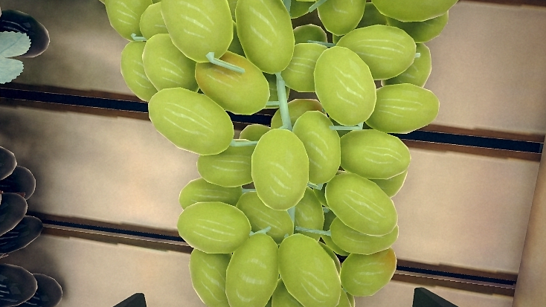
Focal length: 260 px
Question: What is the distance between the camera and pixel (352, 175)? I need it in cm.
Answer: Approximately 9.6 centimeters.

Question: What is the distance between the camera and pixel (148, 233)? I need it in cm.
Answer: Approximately 15.1 centimeters.

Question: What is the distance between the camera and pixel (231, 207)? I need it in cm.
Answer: Approximately 9.8 centimeters.

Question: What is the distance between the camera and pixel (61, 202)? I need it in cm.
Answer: Approximately 14.9 centimeters.

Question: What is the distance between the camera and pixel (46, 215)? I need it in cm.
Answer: Approximately 15.0 centimeters.

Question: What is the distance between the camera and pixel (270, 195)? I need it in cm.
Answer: Approximately 7.5 centimeters.

